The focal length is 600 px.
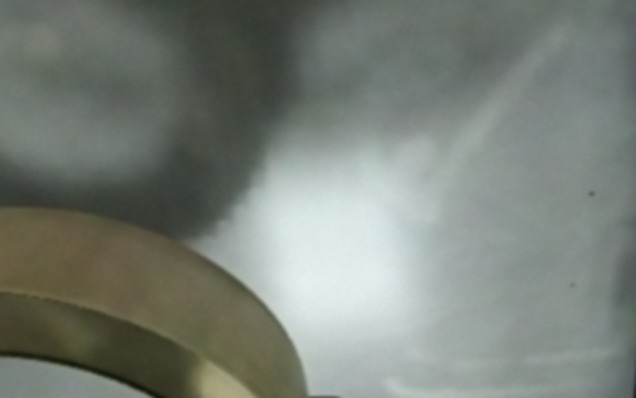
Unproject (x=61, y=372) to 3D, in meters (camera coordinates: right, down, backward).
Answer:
(-0.087, 0.059, -0.201)

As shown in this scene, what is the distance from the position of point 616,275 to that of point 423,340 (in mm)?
61

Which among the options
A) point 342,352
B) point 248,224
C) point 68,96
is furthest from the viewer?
point 342,352

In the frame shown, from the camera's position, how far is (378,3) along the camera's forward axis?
143 millimetres

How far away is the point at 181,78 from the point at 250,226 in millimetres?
48

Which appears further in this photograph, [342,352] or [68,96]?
[342,352]

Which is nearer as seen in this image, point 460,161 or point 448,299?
point 460,161

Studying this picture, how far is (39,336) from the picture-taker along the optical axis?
84mm

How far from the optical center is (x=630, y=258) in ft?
0.615

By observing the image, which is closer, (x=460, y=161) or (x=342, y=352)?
(x=460, y=161)

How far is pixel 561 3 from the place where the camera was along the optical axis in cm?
14.6

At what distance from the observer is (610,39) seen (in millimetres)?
152

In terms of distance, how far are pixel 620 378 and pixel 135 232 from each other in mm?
181

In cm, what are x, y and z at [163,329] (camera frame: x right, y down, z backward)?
(-2.2, 1.9, -8.6)

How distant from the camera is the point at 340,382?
209mm

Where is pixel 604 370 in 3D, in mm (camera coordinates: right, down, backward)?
(93, 56, -211)

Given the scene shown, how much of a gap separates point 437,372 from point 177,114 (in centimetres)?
12.3

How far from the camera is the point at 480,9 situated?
0.146 m

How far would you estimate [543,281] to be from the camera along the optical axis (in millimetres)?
190

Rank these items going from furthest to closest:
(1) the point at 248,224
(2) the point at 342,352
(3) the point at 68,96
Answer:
1. (2) the point at 342,352
2. (1) the point at 248,224
3. (3) the point at 68,96

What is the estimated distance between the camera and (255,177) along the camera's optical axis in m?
0.166

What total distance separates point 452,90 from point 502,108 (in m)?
0.015

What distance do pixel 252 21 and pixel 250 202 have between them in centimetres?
5.1
